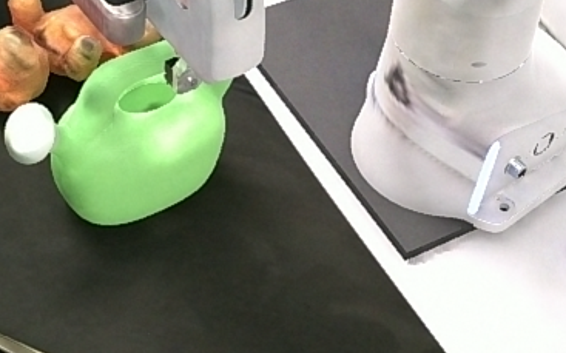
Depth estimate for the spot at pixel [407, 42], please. 45.7 inches.
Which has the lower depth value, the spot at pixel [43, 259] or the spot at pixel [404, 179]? The spot at pixel [43, 259].
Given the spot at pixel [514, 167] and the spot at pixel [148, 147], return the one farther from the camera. The spot at pixel [514, 167].
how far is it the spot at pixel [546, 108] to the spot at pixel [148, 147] 14.7 inches.
